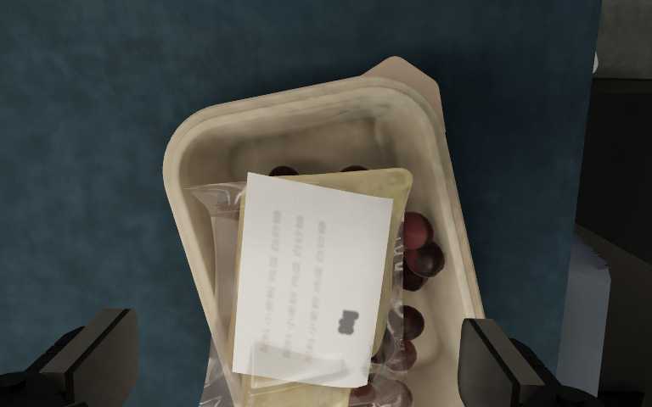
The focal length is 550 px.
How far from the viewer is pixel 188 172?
247 millimetres

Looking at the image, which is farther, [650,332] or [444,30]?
[650,332]

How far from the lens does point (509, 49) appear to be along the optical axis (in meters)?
0.28

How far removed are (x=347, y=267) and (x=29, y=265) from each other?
20.4cm

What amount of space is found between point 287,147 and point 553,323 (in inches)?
7.04

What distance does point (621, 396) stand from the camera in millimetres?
1018

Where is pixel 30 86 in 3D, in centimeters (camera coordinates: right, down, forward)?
(-15.7, -6.2, 29.0)

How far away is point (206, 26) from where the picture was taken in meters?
0.28

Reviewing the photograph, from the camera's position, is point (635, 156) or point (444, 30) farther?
point (635, 156)

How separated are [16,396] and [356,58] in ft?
0.75

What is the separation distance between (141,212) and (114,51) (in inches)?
3.41

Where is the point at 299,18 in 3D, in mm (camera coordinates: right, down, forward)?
(-14, -95, 279)

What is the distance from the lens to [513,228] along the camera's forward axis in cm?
29.8

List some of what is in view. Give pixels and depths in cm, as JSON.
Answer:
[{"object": "dark red grapes", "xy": [424, 253], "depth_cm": 24.7}, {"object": "packaged food", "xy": [276, 284], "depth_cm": 20.9}]

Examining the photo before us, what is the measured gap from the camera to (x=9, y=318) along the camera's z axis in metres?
0.32

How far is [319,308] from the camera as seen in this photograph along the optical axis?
0.688 ft

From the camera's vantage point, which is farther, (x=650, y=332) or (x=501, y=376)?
(x=650, y=332)

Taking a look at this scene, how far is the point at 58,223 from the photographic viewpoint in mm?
305
